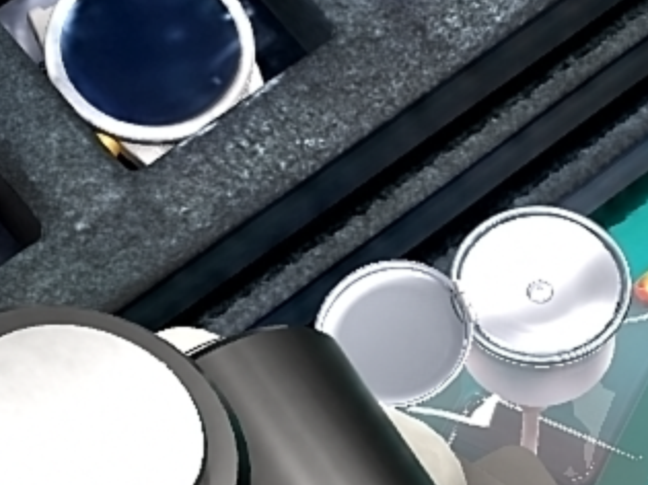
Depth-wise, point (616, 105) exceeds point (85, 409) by 380 millimeters.
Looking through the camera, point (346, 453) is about 745 millimeters away.
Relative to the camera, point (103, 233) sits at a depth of 968 millimeters.
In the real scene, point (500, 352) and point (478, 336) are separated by 7 millimeters, point to point.
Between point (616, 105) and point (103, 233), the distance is 174 millimeters.
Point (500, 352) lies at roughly 952 millimeters from the camera.
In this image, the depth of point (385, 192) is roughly 1021 millimeters.
